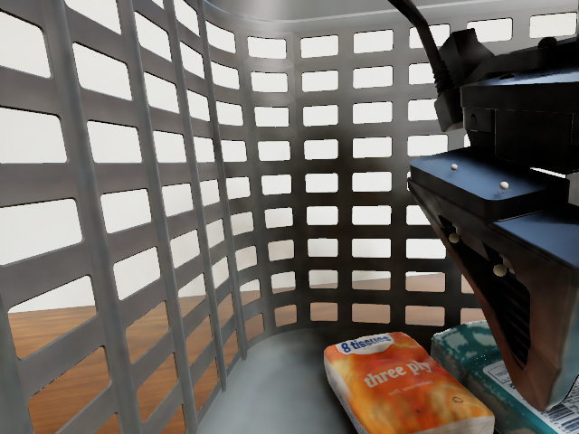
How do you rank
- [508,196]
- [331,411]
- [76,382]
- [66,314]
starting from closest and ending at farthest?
[508,196] < [331,411] < [76,382] < [66,314]

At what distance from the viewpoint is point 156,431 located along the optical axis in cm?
13.0

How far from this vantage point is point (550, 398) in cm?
10.3

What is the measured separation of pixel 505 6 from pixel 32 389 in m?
0.287

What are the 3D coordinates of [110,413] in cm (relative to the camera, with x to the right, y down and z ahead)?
(-5.4, 6.0, 10.8)

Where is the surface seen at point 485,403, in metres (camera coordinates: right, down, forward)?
(0.091, 0.087, 0.165)

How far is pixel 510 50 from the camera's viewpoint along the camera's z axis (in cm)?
21.7

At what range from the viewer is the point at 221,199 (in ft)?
0.677

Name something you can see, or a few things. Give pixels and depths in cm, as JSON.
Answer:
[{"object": "grey plastic basket", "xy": [292, 378], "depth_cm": 21.9}]

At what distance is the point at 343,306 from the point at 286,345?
0.157 ft

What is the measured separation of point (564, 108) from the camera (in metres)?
0.076

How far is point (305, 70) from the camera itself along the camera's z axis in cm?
24.1

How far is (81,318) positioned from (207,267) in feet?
0.926

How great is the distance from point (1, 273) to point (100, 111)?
0.058 m

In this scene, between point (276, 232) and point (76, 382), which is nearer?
point (276, 232)

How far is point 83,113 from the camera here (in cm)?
10.7

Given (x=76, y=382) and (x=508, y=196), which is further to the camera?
(x=76, y=382)

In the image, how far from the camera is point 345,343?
0.687ft
